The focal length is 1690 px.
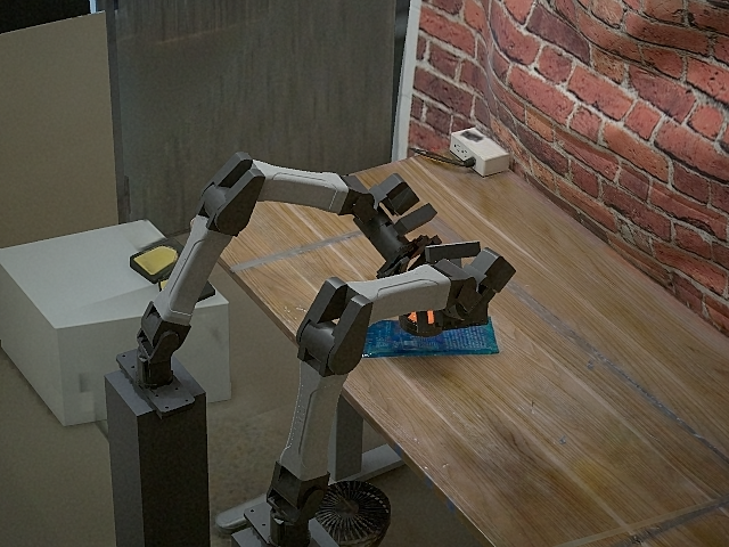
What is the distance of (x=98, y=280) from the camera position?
4.385 meters

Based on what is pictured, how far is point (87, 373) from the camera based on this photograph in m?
4.313

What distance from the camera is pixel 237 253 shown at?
11.498 feet

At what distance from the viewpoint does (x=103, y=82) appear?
183.68 inches

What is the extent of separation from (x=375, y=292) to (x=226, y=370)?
1879mm

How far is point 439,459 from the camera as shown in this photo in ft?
9.768

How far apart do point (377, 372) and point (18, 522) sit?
1.312 metres

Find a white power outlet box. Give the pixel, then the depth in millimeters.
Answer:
(468,141), 3825 millimeters

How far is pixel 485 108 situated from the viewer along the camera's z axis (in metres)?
3.842

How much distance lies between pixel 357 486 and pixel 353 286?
1.581 meters

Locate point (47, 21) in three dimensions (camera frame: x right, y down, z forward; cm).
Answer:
(-84.4, -67.2, 451.0)

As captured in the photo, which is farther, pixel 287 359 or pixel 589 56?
pixel 287 359

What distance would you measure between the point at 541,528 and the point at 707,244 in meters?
0.751

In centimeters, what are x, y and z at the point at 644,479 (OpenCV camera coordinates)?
(48.7, 35.8, 295.0)

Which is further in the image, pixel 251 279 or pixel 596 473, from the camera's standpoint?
pixel 251 279

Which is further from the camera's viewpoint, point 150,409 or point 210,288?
point 210,288

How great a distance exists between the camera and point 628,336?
330.0 cm

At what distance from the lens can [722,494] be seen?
2923mm
